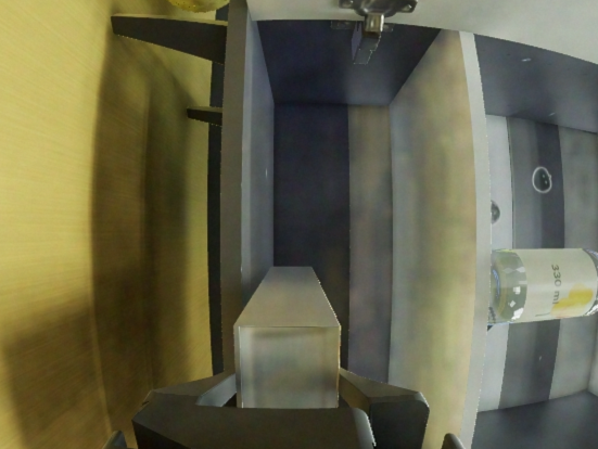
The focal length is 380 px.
Estimate depth: the clear bottle at pixel 552,274. No need to be exact.
26 cm.
depth of pixel 385,234
No need to be exact.
57 cm.
Say the depth of pixel 348,36. No need to be exact.
36 cm.
How far does pixel 266,54 sit from the clear bottle at pixel 552,274? No need to be exact.
37 cm.
